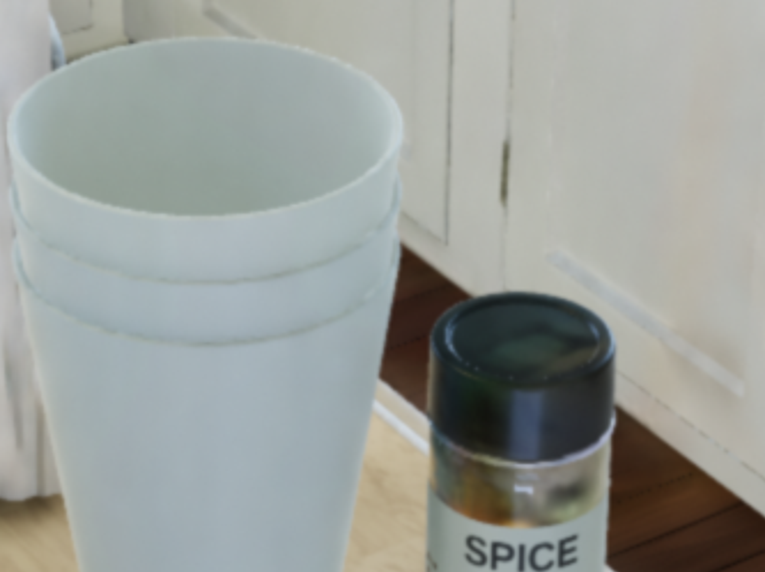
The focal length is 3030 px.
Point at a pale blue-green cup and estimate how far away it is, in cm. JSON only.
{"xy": [256, 419], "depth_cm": 68.1}
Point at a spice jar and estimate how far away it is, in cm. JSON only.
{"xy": [506, 421], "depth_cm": 70.2}
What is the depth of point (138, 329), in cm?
66.9
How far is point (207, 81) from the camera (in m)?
0.732
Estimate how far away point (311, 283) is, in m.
0.668
